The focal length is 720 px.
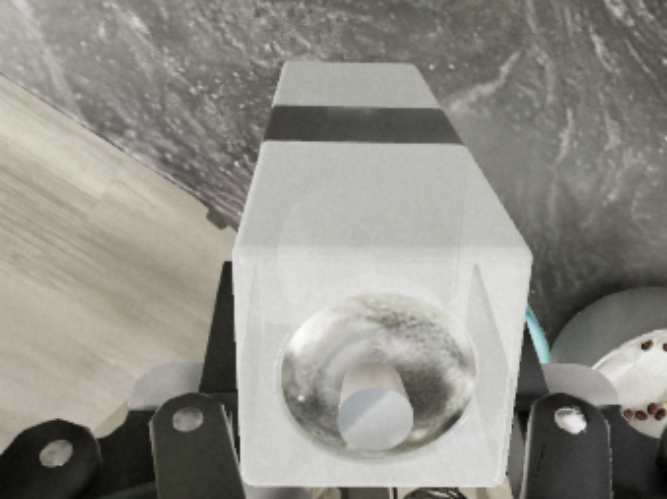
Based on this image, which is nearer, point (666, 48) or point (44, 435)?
point (44, 435)

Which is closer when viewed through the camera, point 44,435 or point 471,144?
point 44,435

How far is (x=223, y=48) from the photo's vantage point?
35.4cm

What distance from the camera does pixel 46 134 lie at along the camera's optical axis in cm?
126.2

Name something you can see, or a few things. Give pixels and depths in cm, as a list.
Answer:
- salt mill [427, 238]: 11.2 cm

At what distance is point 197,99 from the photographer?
1.199 feet

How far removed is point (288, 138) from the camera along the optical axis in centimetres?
15.9

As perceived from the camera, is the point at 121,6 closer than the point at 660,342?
Yes

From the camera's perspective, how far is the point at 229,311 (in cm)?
13.6

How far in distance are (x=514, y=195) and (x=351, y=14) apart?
0.132m

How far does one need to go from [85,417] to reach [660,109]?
1418mm

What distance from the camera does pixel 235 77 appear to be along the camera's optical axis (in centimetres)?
36.0

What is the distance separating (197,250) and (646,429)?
40.23 inches

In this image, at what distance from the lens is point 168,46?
1.159 ft

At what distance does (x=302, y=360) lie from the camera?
11.5cm

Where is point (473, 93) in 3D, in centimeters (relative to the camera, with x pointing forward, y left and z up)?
(36.5, -7.2, 8.1)

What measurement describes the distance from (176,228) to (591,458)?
4.212 feet

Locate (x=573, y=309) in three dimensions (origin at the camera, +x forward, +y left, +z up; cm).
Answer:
(42.2, -13.9, -3.4)
